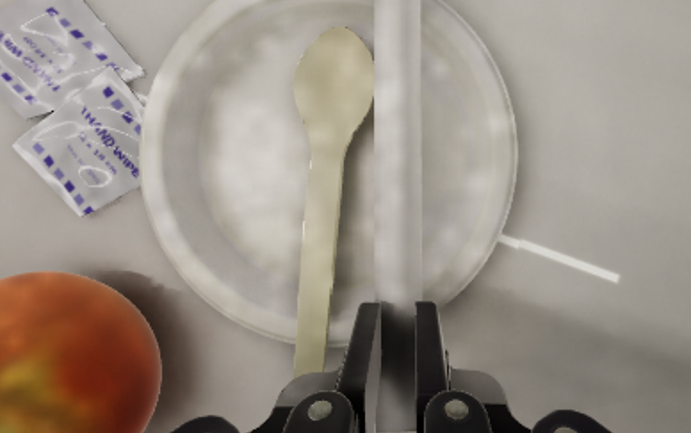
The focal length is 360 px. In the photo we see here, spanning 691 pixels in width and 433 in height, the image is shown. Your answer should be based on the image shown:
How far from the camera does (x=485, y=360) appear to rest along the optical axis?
157 millimetres

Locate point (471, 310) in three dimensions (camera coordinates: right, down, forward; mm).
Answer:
(57, 40, 156)

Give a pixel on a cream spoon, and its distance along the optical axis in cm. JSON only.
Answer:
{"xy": [317, 79], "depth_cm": 15.4}

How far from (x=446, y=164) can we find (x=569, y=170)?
0.178ft

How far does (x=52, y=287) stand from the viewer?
15.4cm

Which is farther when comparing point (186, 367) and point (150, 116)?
point (186, 367)

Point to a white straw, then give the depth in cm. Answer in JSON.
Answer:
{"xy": [396, 166], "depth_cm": 11.1}

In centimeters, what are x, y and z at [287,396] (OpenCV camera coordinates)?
(-1.0, 3.7, 8.7)

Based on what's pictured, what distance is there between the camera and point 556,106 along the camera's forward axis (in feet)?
0.454

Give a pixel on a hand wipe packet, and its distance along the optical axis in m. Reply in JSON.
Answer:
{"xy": [57, 54], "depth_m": 0.179}

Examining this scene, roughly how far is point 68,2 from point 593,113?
0.237 meters

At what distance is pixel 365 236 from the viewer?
160mm

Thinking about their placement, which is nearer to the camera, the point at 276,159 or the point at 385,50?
the point at 385,50

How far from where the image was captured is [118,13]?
17.5 cm

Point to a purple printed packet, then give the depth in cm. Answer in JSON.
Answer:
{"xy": [100, 150], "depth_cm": 17.9}

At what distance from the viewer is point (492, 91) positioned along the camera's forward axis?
0.129m

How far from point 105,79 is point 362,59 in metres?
0.113

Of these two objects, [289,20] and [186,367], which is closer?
[289,20]

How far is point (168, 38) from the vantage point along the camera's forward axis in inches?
6.74

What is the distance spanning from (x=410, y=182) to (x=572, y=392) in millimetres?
123

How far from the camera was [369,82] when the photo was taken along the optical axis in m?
0.147
